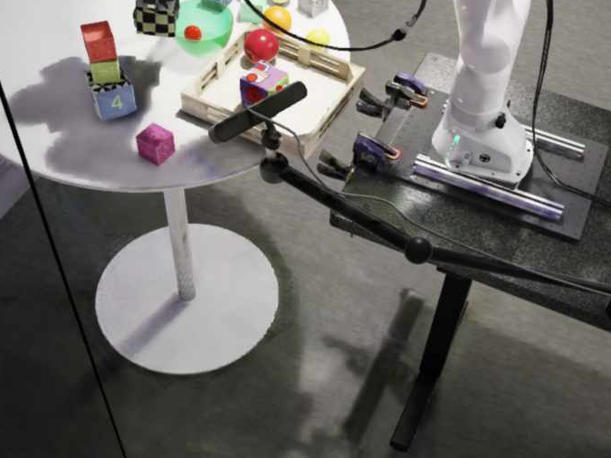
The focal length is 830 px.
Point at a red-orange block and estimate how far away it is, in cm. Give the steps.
Position in the image: (98, 34)
Edges: (95, 22), (102, 60)
Apparent size = sqrt((102 - 95)^2 + (60 - 22)^2) = 39 px
Actual size ≈ 7.5 cm
Distance from the camera = focal length * actual size / apparent size = 830 * 7.5 / 39 = 159.6 cm
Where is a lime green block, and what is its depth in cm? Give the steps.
Position in the image: (106, 68)
Edges: (91, 73), (119, 68)
Apparent size = sqrt((119 - 91)^2 + (73 - 68)^2) = 28 px
Actual size ≈ 5.6 cm
Distance from the camera = focal length * actual size / apparent size = 830 * 5.6 / 28 = 166.0 cm
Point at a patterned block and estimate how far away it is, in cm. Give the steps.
Position in the image: (107, 97)
Edges: (91, 96), (133, 85)
Apparent size = sqrt((133 - 91)^2 + (96 - 85)^2) = 43 px
Actual size ≈ 8.9 cm
Distance from the camera = focal length * actual size / apparent size = 830 * 8.9 / 43 = 171.8 cm
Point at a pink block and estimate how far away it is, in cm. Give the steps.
Position in the image: (159, 147)
Edges: (141, 156), (170, 131)
Apparent size = sqrt((170 - 141)^2 + (156 - 131)^2) = 38 px
Actual size ≈ 8.2 cm
Distance from the camera = focal length * actual size / apparent size = 830 * 8.2 / 38 = 179.1 cm
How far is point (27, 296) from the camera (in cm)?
272.4
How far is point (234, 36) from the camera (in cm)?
195.7
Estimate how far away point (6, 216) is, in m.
2.917
